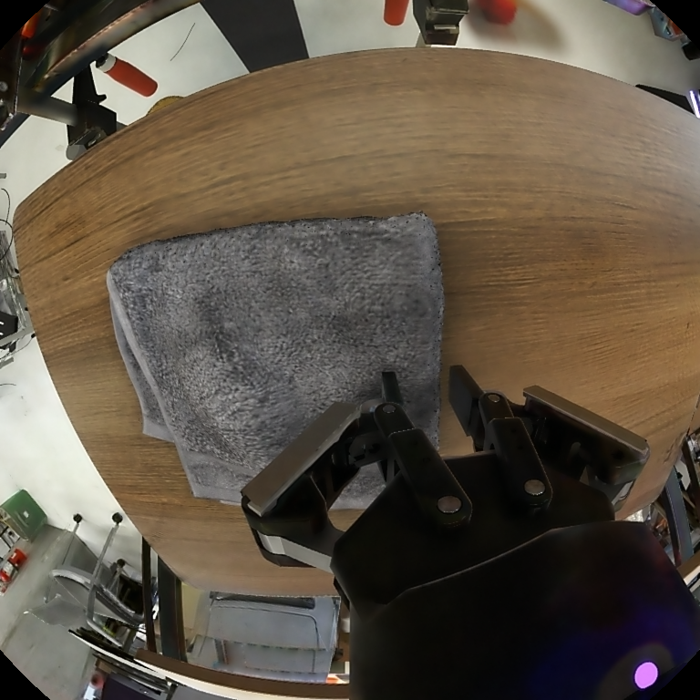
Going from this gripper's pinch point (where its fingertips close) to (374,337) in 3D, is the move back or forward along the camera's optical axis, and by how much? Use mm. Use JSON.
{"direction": "back", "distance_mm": 19}

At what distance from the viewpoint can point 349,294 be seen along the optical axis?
0.140m

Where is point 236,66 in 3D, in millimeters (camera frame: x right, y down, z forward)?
(-336, -837, 631)

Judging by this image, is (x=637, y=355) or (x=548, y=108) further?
(x=637, y=355)

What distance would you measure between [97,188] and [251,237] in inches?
5.16

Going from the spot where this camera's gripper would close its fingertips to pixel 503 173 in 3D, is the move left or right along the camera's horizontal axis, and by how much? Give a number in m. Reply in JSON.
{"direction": "right", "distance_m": 0.045}

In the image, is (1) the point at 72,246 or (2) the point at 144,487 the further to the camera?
(2) the point at 144,487

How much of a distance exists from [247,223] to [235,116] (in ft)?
0.208

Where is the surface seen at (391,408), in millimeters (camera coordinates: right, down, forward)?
(16, 23, 123)

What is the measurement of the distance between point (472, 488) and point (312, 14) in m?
1.171

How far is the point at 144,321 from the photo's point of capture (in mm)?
141

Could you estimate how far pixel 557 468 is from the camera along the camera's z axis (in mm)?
103

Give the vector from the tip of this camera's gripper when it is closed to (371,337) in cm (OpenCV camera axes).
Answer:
(-2.9, -2.4, -1.9)

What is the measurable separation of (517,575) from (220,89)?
220 mm

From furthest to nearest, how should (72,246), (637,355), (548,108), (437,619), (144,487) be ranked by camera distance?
1. (144,487)
2. (637,355)
3. (72,246)
4. (548,108)
5. (437,619)

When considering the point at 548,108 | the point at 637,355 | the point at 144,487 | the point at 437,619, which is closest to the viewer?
the point at 437,619

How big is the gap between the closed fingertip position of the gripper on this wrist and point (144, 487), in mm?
247

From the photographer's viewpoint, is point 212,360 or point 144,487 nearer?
point 212,360

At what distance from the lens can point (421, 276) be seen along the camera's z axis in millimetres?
133

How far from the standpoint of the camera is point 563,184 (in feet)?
0.459

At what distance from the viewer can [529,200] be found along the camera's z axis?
145mm

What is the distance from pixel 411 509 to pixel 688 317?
305 millimetres

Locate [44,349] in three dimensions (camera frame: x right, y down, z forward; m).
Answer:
(-0.254, 0.000, 0.177)

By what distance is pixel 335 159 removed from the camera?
141 mm

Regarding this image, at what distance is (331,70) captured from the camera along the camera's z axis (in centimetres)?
12.2

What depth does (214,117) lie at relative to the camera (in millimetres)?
130

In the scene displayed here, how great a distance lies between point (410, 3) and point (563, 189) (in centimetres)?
106.2
